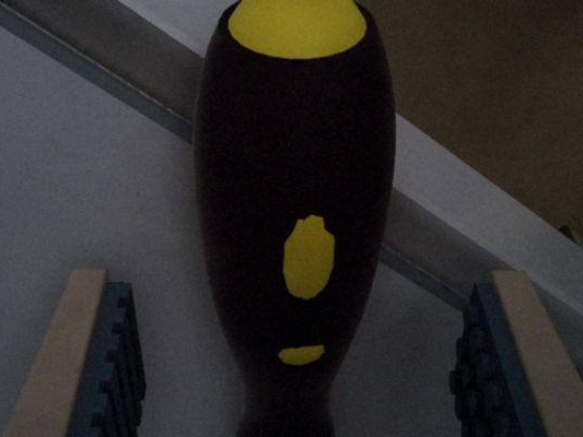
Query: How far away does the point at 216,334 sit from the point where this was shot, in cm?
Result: 13
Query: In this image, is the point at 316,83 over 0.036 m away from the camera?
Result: yes
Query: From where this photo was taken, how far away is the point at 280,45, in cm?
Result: 7
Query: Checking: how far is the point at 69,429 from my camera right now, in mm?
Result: 74
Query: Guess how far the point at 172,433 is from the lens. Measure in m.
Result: 0.14
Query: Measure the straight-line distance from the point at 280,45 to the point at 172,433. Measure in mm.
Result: 91
